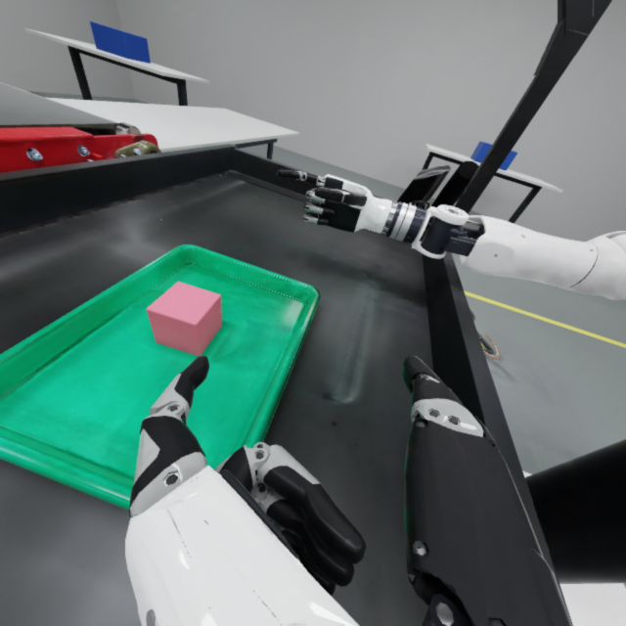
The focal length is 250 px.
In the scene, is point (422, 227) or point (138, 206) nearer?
point (422, 227)

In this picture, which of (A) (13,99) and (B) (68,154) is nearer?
(B) (68,154)

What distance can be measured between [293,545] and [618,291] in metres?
0.515

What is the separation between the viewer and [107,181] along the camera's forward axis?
0.505m

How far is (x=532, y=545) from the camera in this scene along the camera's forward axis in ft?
0.200

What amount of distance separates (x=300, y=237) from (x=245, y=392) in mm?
443

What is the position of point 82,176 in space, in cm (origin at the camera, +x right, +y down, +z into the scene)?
(-42.8, -25.3, 46.1)

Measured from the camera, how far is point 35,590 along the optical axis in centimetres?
16.2

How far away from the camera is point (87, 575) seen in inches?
6.73

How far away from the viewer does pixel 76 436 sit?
8.81 inches

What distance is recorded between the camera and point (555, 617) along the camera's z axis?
0.050 metres

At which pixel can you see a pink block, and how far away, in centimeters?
(176, 312), 27.8 centimeters

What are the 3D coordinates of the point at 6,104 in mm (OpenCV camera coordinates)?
(-637, -434, 517)

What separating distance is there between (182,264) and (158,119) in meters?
1.353

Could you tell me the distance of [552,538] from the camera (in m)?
0.352

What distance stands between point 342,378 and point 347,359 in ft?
0.115

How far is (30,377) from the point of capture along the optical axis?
0.251 metres

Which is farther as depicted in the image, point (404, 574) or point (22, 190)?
point (22, 190)
